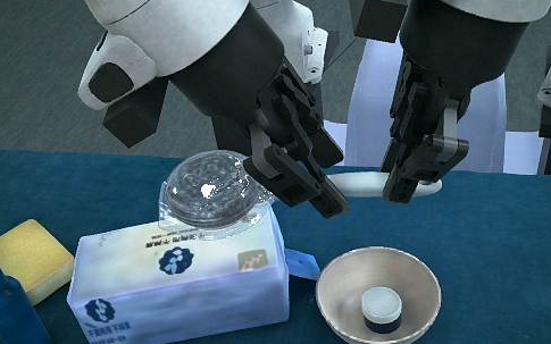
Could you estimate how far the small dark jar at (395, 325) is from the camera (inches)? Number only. 24.9
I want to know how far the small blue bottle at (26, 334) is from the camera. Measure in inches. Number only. 25.5
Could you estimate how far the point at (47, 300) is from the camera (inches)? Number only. 28.9
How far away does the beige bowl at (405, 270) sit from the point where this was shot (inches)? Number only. 26.1
